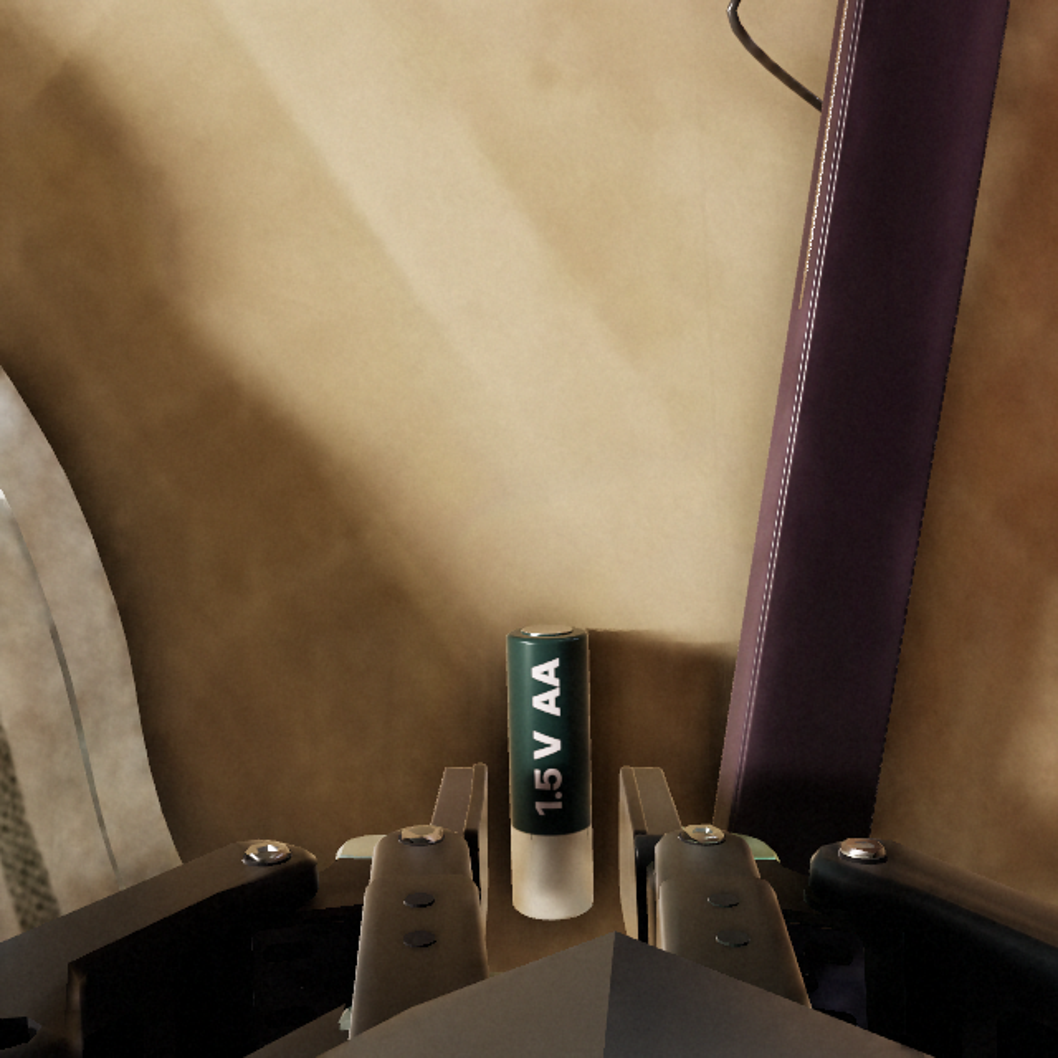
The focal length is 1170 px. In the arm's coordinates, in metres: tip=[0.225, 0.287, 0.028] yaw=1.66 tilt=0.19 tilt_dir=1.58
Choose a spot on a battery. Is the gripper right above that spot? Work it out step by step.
Battery: at (556, 835)
Going straight down, the gripper lands at: (546, 818)
Error right in the picture ≈ 0.002 m
Error up in the picture ≈ -0.003 m
Picture right, in the arm's axes = (cos(yaw), sin(yaw)) = (cos(1.66), sin(1.66)) = (-0.089, 0.996)
Picture up, in the arm's axes = (-sin(yaw), cos(yaw)) = (-0.996, -0.089)
Move = error right × picture right + error up × picture up = 0.002 × (-0.089, 0.996) + (-0.003) × (-0.996, -0.089) = (0.003, 0.002) m
Target = tip + move = (0.225, 0.287) + (0.003, 0.002) = (0.228, 0.289) m
Distance to move = √(0.003² + 0.002²) = 0.004 m
Lined up (within 0.02 m)? 0.004 < 0.02, so yes
